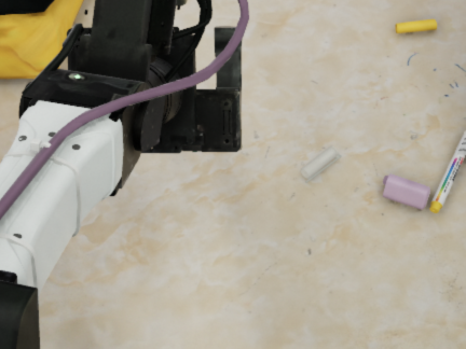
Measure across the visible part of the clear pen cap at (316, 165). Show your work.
Real span: about 4.2 cm
Endpoints: (303, 176), (337, 150)
Apparent span = sqrt((337 - 303)^2 + (176 - 150)^2) = 43 px
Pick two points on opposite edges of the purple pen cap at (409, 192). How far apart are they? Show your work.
Real span: about 4.2 cm
Endpoints: (384, 184), (428, 199)
Apparent span = sqrt((428 - 384)^2 + (199 - 184)^2) = 46 px
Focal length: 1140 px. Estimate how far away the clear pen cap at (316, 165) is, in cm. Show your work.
Distance = focal length * real span / apparent span = 1140 * 4.2 / 43 = 111.3 cm
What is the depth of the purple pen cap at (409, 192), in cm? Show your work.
Distance = focal length * real span / apparent span = 1140 * 4.2 / 46 = 104.1 cm
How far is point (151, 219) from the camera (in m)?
1.103
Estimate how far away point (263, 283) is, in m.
1.049
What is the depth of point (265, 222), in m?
1.088
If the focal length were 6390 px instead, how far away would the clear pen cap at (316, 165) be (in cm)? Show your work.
Distance = focal length * real span / apparent span = 6390 * 4.2 / 43 = 624.1 cm
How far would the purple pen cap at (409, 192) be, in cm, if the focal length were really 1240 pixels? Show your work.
Distance = focal length * real span / apparent span = 1240 * 4.2 / 46 = 113.2 cm
